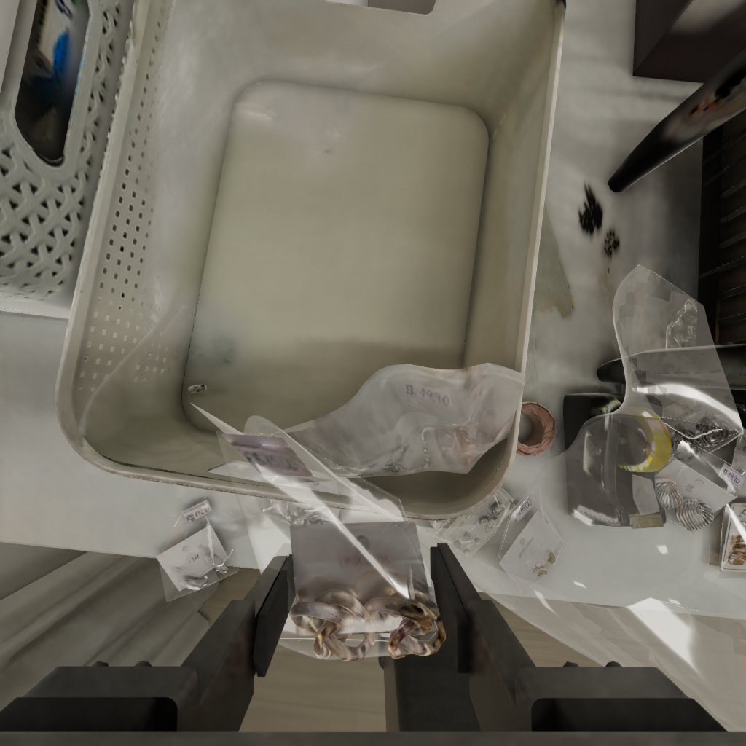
required lateral move for the black plastic basket at x=709, y=116: right
fingertips to the black plastic basket at x=709, y=116 along approach axis (meters): 0.078
